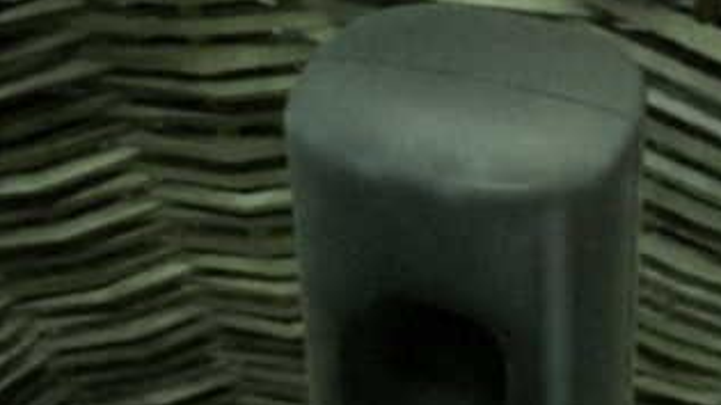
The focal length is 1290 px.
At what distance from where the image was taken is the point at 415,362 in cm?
8.3

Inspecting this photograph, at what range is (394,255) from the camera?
0.227 feet

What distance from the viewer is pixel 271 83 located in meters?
0.182

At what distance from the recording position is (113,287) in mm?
217

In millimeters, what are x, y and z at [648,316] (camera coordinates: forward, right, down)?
(195, 45, 18)

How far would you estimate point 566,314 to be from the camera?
0.070m

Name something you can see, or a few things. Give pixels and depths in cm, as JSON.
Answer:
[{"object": "utensil handle", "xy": [426, 172], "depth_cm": 6.5}]

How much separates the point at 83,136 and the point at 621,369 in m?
0.127

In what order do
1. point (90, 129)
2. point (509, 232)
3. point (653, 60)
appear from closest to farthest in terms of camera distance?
point (509, 232)
point (653, 60)
point (90, 129)

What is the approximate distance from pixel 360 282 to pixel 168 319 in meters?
0.160

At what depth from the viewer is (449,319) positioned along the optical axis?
8.2 cm

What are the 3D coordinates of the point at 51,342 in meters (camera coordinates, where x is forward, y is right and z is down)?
(0.227, -0.053, 0.024)

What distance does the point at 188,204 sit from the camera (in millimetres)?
207

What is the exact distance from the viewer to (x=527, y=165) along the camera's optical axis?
0.065m

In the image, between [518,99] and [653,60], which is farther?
[653,60]

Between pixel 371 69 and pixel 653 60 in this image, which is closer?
pixel 371 69

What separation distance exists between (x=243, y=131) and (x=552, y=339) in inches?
5.13
